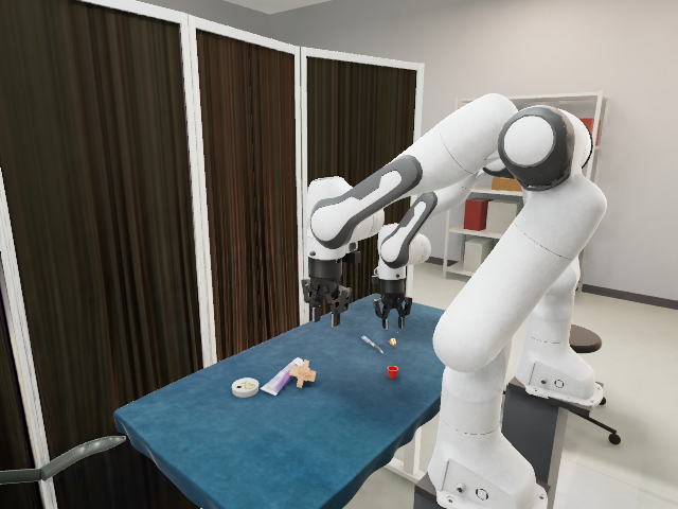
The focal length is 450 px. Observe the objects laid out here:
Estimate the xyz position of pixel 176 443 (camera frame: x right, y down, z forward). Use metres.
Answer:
(-0.366, 0.425, 1.003)

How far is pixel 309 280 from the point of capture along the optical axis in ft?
3.52

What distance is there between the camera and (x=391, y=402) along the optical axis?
116.9cm

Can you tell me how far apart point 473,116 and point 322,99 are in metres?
1.21

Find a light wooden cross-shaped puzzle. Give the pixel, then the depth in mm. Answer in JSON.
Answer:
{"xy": [309, 374], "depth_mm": 1234}

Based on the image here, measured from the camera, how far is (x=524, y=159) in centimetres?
62.9

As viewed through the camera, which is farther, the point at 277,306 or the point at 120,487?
the point at 277,306

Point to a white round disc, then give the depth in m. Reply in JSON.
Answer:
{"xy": [247, 388], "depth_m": 1.191}

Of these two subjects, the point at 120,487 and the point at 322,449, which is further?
the point at 120,487

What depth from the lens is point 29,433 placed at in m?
1.11

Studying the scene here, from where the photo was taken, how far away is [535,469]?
1252mm

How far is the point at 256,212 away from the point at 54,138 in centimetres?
71.0

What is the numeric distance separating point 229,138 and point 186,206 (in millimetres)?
285

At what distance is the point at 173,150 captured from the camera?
1.32 m

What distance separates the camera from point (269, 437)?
1027 millimetres

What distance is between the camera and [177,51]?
127.9 cm

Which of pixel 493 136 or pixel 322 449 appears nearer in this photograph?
pixel 493 136

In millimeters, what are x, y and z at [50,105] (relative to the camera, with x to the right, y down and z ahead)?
(-683, -352, 1054)

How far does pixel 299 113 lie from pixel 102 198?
2.831ft
